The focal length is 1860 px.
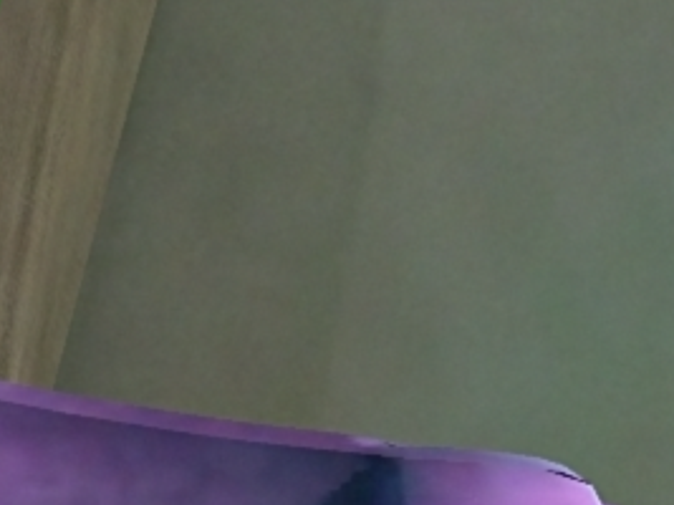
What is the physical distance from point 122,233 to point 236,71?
61mm

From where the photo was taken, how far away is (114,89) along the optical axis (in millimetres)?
525

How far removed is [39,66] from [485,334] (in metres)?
0.132

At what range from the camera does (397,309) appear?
1.532ft

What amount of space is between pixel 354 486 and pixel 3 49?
14.98 inches

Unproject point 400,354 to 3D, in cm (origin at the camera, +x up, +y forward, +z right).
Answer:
(-2.5, 45.8, 1.6)

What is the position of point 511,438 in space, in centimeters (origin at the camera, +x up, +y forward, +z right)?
(-4.4, 43.6, 4.1)

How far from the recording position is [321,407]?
0.455 metres

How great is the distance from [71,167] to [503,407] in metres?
0.135

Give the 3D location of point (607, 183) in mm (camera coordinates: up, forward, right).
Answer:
(18, 474, 69)

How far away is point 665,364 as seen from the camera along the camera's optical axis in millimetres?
437

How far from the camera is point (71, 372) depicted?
0.481 m

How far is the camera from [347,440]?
95 mm

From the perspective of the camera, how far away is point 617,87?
1.618 ft

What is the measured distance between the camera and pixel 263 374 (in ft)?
1.526

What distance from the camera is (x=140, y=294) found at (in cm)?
49.1
